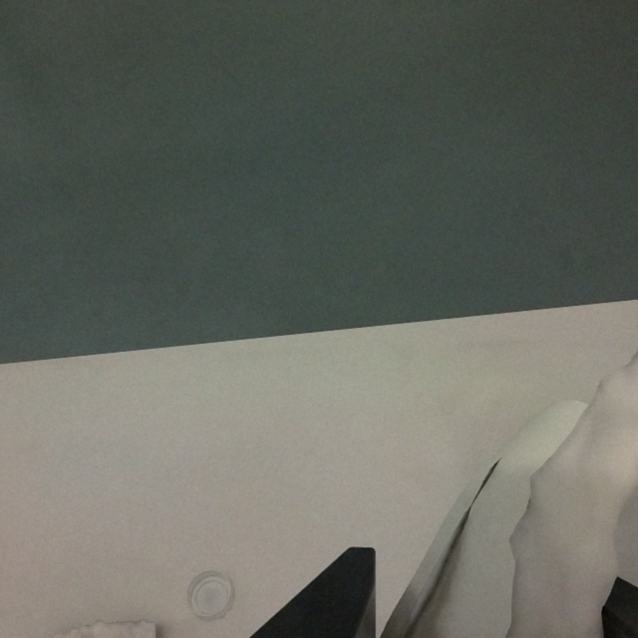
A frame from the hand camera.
The range offset of the spot at (331, 285) beyond the clear bottle cap seen at (207, 594) is 1.22 m.
Of the spot at (204, 198) and the spot at (280, 317), the one nearer the lens is the spot at (280, 317).
The extra depth of the spot at (538, 304) over the spot at (523, 524) is 1.48 m.
The distance from the camera to the spot at (571, 177) is 1.85 m.
